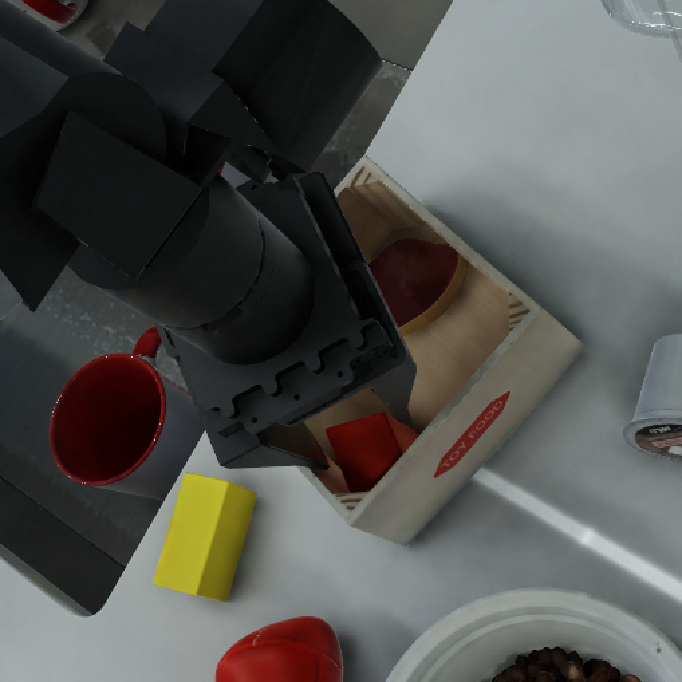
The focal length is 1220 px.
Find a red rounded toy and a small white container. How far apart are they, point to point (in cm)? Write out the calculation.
Red rounded toy: pixel (300, 670), depth ≈ 56.2 cm
Small white container: pixel (667, 413), depth ≈ 52.3 cm
Difference across the image ≈ 20.0 cm
Depth difference = 56.2 - 52.3 = 3.9 cm
Straight-line distance = √(difference across the image² + depth difference²) = √(20.0² + 3.9²) = 20.4 cm
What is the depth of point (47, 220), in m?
0.342
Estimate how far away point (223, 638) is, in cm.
63.7
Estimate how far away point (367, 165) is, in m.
0.600
